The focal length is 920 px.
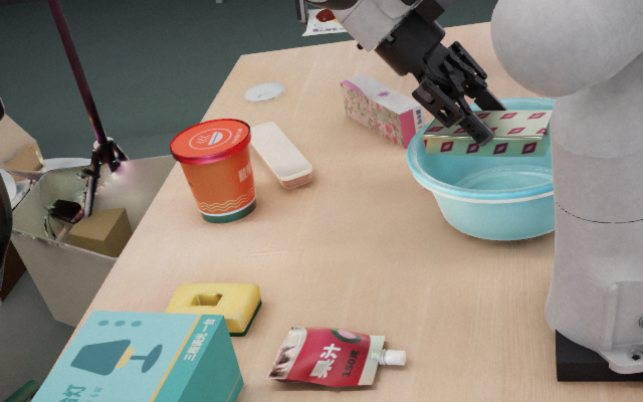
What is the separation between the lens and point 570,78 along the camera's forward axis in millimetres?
690

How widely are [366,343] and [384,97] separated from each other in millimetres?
512

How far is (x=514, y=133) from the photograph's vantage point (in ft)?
3.480

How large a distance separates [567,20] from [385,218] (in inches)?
21.98

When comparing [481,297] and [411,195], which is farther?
[411,195]

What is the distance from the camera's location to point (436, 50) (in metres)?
1.084

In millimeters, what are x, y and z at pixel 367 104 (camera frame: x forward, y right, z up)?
(1399, 69, 147)

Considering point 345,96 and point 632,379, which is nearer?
point 632,379

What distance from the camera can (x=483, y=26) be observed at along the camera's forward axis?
1705 mm

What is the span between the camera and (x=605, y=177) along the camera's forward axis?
0.795 meters

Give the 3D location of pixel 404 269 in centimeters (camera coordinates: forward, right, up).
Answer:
(109.0, 9.8, -8.1)

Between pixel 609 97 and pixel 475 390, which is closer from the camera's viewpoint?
pixel 609 97

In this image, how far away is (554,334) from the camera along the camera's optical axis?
0.945 meters

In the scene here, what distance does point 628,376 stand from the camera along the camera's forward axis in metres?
0.864

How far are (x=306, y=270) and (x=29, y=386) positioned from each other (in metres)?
1.147

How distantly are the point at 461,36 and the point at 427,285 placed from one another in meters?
0.754

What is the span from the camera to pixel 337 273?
1.109 metres

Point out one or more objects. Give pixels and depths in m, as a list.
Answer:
- red pouch [305, 363]: 0.946 m
- dark pole [104, 145]: 2.400 m
- teal box [232, 387]: 0.936 m
